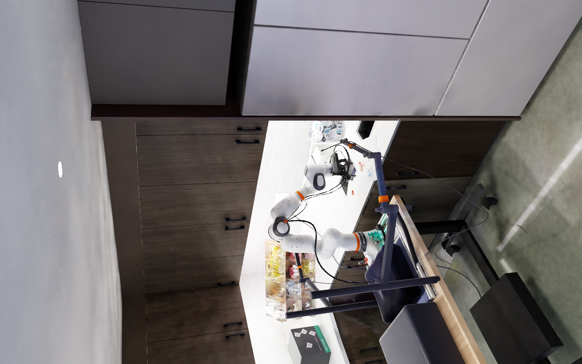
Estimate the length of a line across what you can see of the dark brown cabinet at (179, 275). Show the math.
Physical size: about 78.7 cm
Endpoints: (144, 279), (241, 270)
Size in the image = sqrt((241 - 144)^2 + (279 - 270)^2) = 97 px
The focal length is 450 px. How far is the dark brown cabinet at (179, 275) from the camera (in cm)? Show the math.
Distance = focal length * physical size / size in the image = 450 * 78.7 / 97 = 365.1 cm
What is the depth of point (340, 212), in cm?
330.6
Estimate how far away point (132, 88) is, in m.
2.059
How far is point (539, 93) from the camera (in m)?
2.632
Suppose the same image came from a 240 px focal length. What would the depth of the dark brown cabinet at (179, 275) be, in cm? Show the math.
Distance = focal length * physical size / size in the image = 240 * 78.7 / 97 = 194.7 cm
